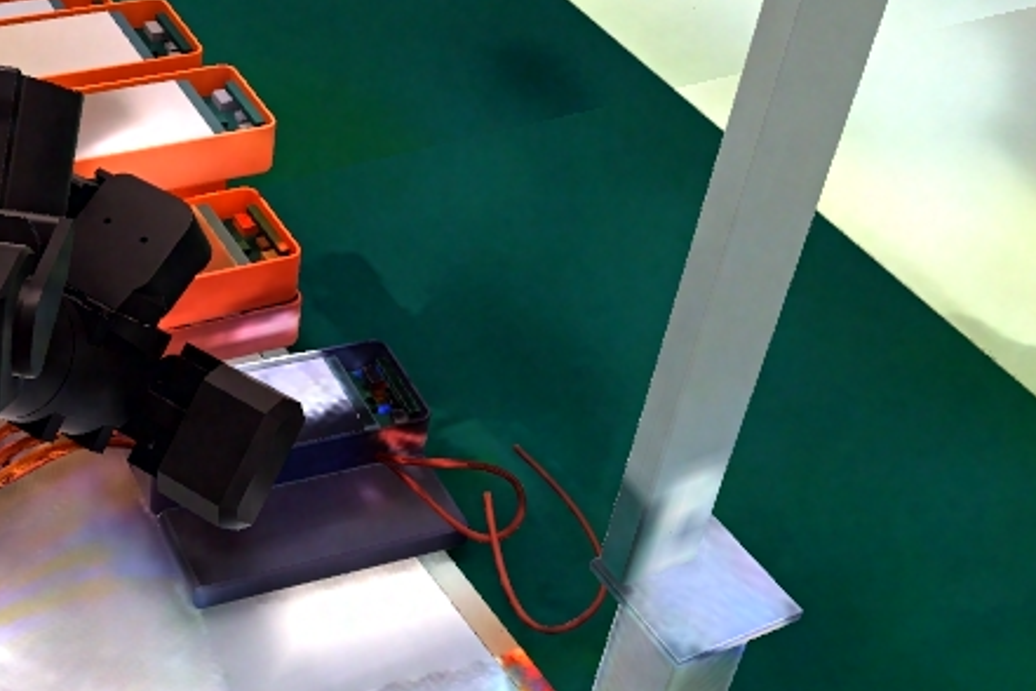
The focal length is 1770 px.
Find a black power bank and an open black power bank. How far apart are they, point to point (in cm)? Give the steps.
Black power bank: pixel (308, 546), depth ≈ 84.7 cm
Open black power bank: pixel (339, 412), depth ≈ 89.9 cm
Difference across the image ≈ 6.6 cm
Depth difference = 89.9 − 84.7 = 5.2 cm
Distance = √(difference across the image² + depth difference²) = √(6.6² + 5.2²) = 8.4 cm
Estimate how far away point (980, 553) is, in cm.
92.3
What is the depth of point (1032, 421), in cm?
100.8
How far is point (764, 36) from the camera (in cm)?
51.5
